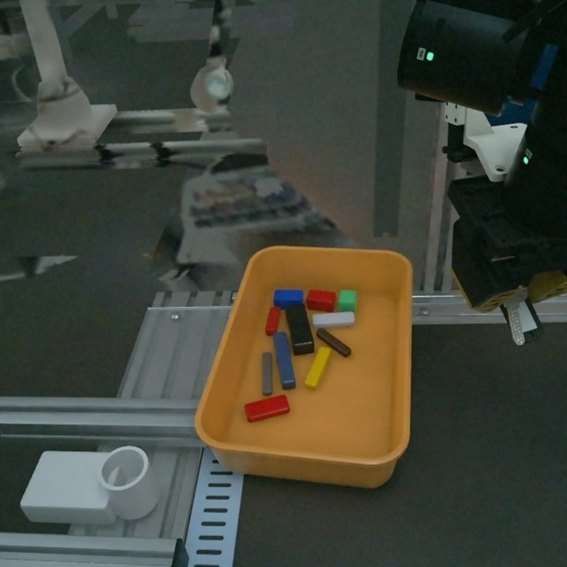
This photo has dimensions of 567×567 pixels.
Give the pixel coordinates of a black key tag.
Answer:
[520,327]

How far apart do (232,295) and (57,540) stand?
0.327m

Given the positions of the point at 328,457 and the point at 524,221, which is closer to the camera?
the point at 524,221

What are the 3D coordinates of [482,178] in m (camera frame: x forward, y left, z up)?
(0.367, -0.125, 0.066)

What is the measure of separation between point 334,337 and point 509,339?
0.175 metres

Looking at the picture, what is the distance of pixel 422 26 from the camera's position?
11.31 inches

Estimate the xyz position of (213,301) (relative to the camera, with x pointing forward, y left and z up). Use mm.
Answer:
(667, 79, -21)

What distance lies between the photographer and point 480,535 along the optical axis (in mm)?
435

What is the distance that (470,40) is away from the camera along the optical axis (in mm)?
281

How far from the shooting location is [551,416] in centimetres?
51.1

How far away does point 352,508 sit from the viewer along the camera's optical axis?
0.460 meters

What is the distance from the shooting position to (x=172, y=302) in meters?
0.670

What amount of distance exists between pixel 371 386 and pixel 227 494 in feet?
0.538

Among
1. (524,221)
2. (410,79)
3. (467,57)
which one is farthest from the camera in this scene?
(524,221)

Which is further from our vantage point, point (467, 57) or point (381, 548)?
point (381, 548)

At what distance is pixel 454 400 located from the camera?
20.95 inches

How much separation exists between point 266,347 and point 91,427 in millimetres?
185

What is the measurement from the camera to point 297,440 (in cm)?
50.9
